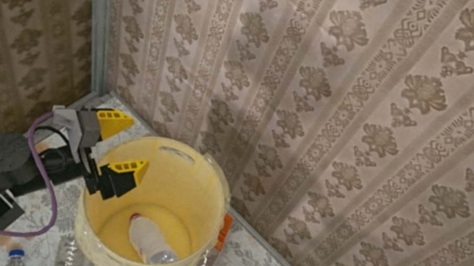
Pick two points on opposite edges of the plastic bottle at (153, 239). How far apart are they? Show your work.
Physical size ~ 6.3 cm
Edge pixels: (136, 250), (163, 233)
Size in the image = sqrt((163 - 136)**2 + (250 - 233)**2) = 32 px
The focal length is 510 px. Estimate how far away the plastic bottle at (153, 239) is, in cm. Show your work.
Depth = focal length * physical size / size in the image = 510 * 6.3 / 32 = 100.4 cm
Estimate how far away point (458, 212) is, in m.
0.794
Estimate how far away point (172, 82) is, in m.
1.161
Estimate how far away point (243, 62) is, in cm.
94.8
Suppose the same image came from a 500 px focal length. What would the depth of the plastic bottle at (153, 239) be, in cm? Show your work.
Depth = focal length * physical size / size in the image = 500 * 6.3 / 32 = 98.4 cm
